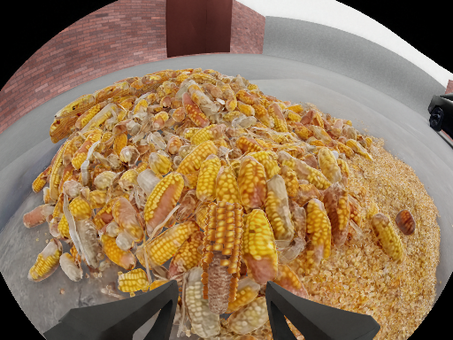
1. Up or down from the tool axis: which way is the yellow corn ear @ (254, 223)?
up
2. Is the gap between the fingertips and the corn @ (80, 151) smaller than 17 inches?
Yes.
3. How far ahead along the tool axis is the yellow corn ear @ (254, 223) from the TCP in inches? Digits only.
2.6
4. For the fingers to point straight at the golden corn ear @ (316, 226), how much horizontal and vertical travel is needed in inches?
right: 4.4 / up: 0.4
